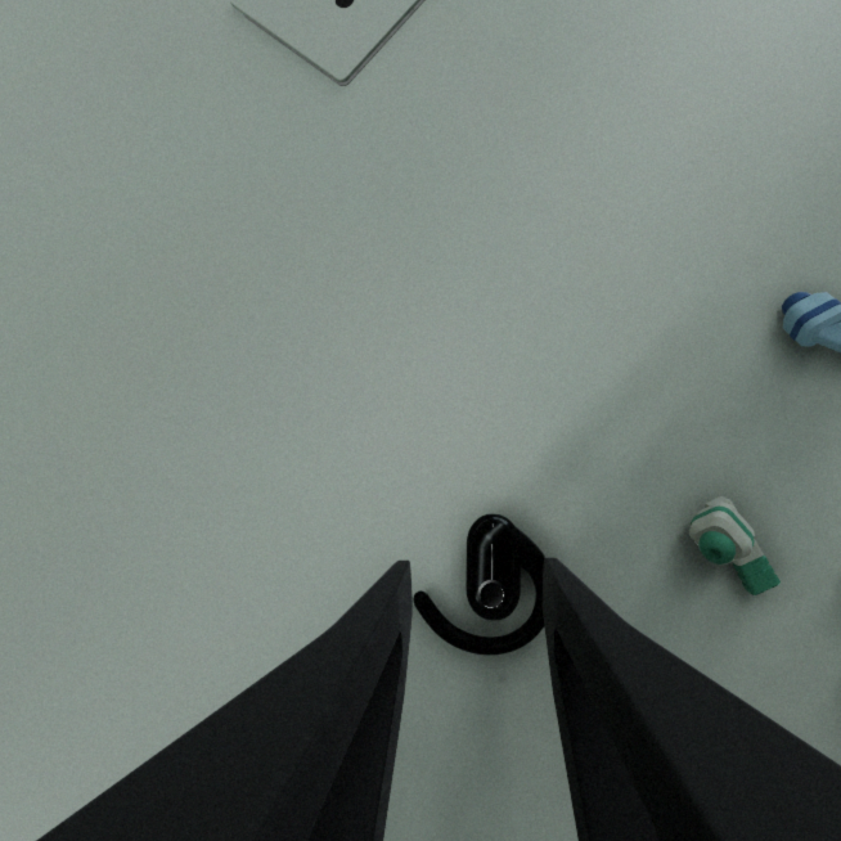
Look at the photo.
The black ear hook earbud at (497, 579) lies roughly 1.3 inches from the fingertips.
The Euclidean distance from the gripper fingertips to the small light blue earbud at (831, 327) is 4.9 inches.
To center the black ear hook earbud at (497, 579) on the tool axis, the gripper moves 0.2 inches to the right and 0.8 inches down.
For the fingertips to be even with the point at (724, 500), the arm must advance 1.2 inches.
